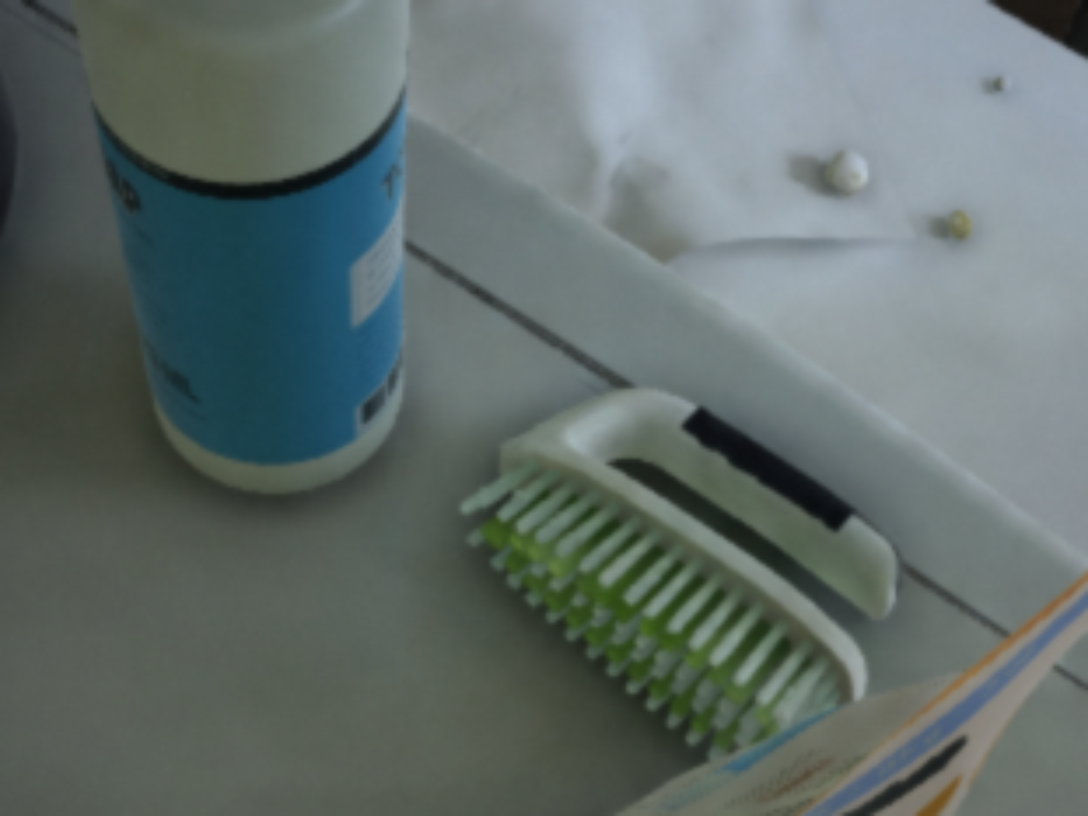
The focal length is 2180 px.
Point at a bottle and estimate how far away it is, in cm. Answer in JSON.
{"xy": [253, 173], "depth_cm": 40.8}
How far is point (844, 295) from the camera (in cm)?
93.9
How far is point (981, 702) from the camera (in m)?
0.345
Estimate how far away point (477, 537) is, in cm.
52.0
